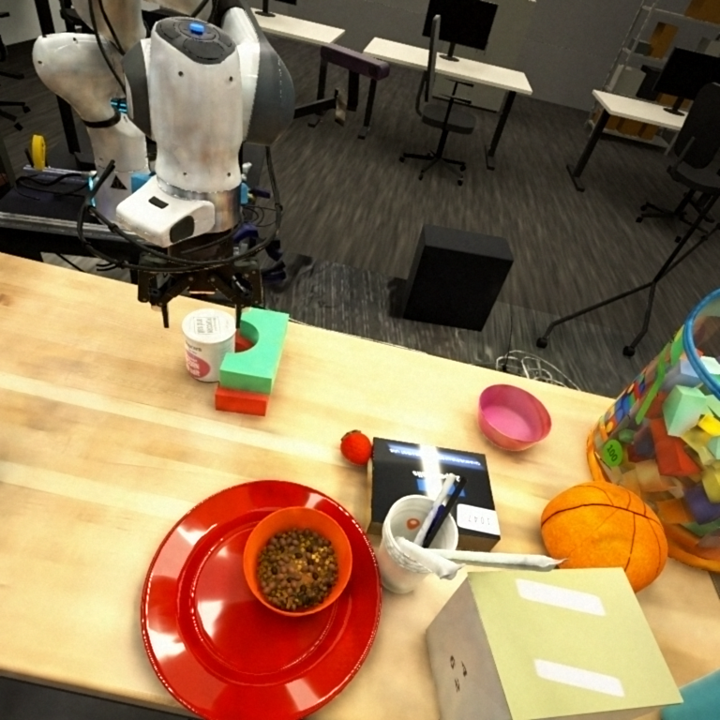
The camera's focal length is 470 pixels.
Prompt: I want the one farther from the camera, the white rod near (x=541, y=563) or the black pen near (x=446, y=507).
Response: black pen

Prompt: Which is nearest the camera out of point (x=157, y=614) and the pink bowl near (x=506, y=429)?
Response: point (x=157, y=614)

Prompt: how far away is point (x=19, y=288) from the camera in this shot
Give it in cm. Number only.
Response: 81.4

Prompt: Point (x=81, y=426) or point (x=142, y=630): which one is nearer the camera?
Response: point (x=142, y=630)

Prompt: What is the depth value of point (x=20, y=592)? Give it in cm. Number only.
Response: 49.3

